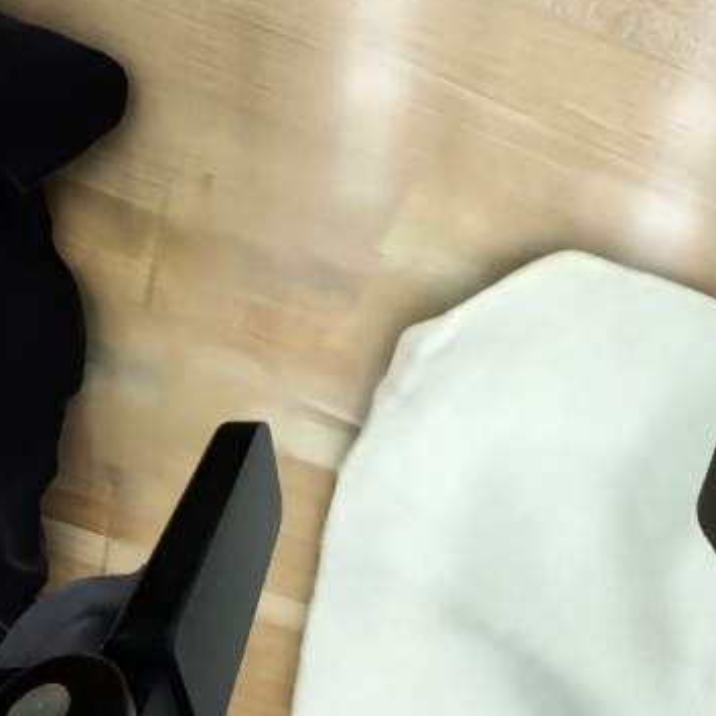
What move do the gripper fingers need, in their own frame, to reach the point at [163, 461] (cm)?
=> 15.4 cm left, 14.3 cm down and 15.9 cm forward.
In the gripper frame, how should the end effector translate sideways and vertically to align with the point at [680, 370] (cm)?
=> 10.9 cm right and 6.7 cm down.
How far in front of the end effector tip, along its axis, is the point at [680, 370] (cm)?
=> 13.3 cm.
